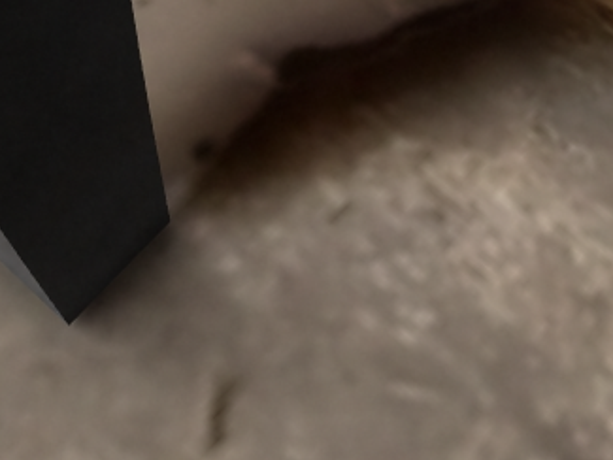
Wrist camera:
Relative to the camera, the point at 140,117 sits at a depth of 0.14 meters.
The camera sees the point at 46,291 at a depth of 0.15 meters.
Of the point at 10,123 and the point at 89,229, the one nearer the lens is the point at 10,123.
